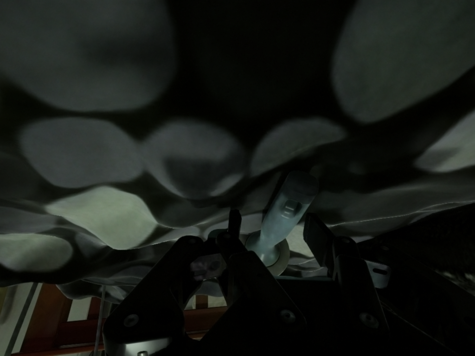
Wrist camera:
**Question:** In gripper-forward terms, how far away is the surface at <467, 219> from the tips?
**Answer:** 2.4 centimetres.

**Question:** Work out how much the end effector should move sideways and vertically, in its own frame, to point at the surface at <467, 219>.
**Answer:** Right by 18.5 centimetres and down by 1.1 centimetres.

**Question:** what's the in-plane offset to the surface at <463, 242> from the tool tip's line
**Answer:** Right by 17.5 centimetres and down by 2.8 centimetres.

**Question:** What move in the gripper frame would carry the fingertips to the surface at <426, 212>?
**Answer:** Right by 16.9 centimetres, down by 1.5 centimetres and forward by 4.7 centimetres.

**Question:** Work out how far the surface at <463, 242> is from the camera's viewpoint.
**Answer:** 18.9 centimetres.

